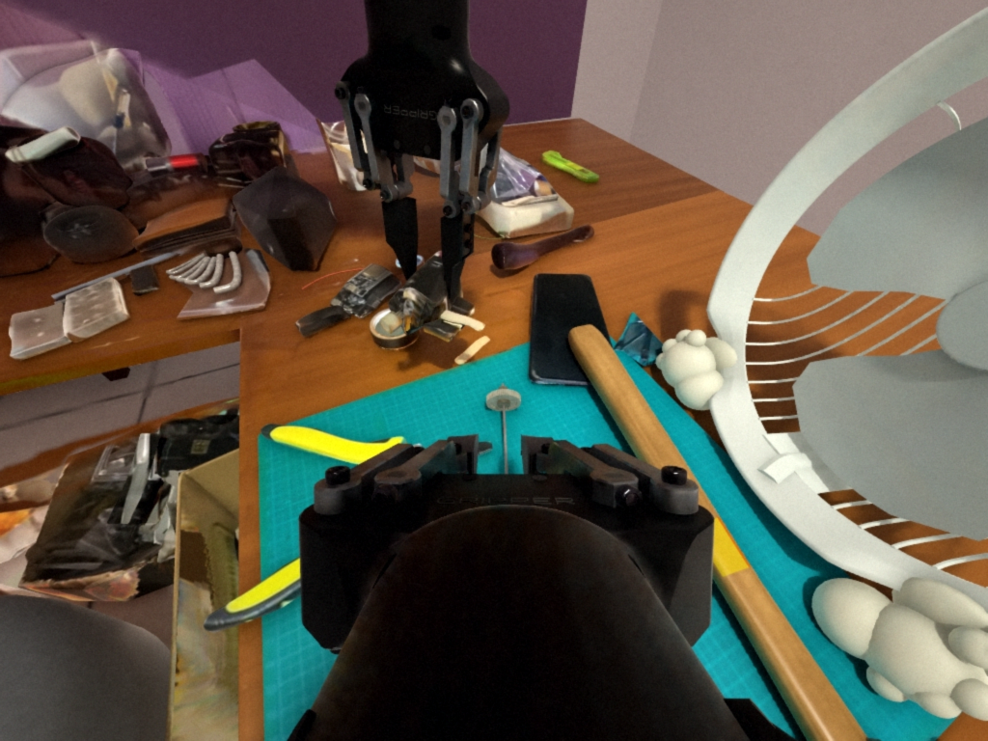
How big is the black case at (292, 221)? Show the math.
Physical size ≈ 12.4 cm
Edge pixels: (246, 187), (325, 245)
Size in pixels = √((325 - 246)² + (245 - 187)²) = 98 px
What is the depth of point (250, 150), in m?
0.462
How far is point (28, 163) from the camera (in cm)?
40.6
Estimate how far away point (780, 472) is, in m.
0.228
